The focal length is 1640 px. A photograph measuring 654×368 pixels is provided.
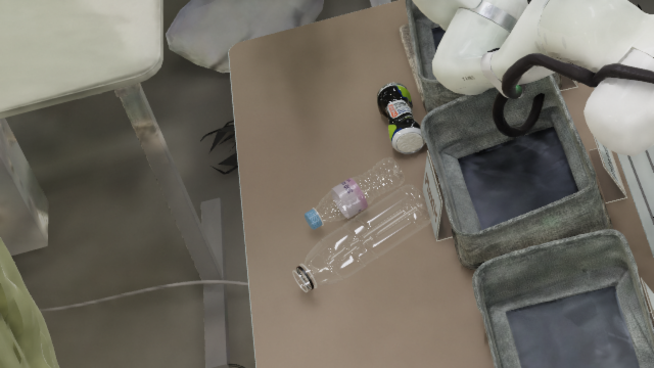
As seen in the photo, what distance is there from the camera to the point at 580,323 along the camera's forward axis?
2318 millimetres

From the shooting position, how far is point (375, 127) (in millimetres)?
2735

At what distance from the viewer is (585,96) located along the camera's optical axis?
8.727 feet

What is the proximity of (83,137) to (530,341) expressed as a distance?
2242 millimetres

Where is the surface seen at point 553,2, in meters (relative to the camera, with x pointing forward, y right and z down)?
(2.176, 0.300, -0.240)

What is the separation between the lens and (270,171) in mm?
2722

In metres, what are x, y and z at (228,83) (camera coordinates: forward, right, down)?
(4.337, -0.260, -0.266)

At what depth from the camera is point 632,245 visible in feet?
7.89

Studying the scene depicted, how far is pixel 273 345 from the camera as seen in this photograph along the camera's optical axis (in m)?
2.44

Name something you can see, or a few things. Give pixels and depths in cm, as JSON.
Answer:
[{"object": "small can", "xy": [388, 106], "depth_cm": 268.9}, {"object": "clear plastic bottle", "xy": [344, 196], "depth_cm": 256.1}]

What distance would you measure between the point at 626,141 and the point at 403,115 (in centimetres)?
64.0

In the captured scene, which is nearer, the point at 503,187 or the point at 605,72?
the point at 605,72

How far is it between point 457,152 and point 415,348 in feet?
1.28

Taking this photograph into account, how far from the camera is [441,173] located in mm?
2552

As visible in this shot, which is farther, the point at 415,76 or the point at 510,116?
the point at 415,76

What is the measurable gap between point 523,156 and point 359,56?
42.6 centimetres

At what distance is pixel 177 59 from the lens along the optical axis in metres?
4.47
